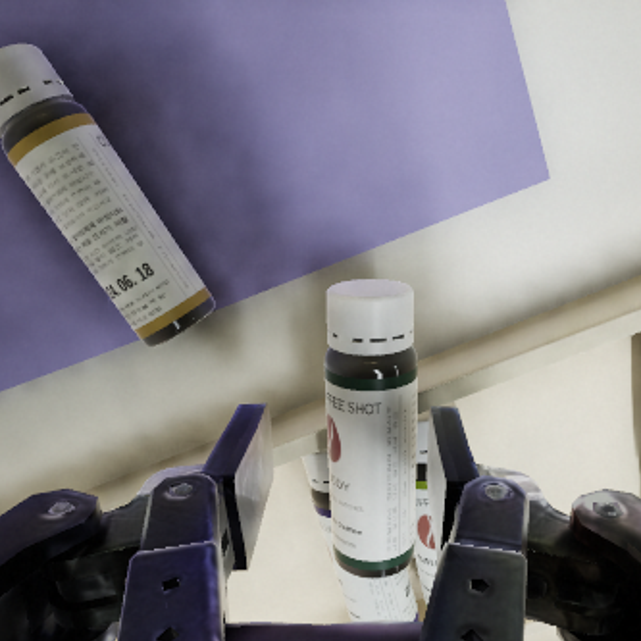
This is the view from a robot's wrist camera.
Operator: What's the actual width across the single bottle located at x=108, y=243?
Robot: 2.3 centimetres
